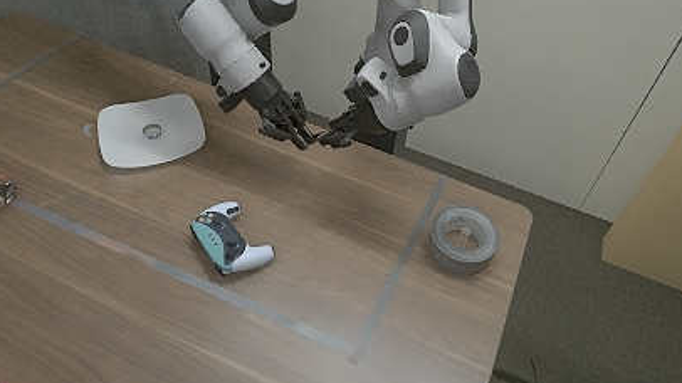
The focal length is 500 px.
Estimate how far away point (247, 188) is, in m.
1.07
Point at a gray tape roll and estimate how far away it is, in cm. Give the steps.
Pixel: (442, 254)
Edges: (430, 224), (493, 255)
Size in the image = √((493 − 430)² + (255 − 224)²) = 70 px
True size ≈ 13.6 cm
Depth = focal length × true size ÷ size in the image = 500 × 13.6 ÷ 70 = 97.1 cm
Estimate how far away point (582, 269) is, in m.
2.09
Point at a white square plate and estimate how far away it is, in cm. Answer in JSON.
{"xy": [168, 115], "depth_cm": 118.2}
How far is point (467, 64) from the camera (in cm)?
78.3
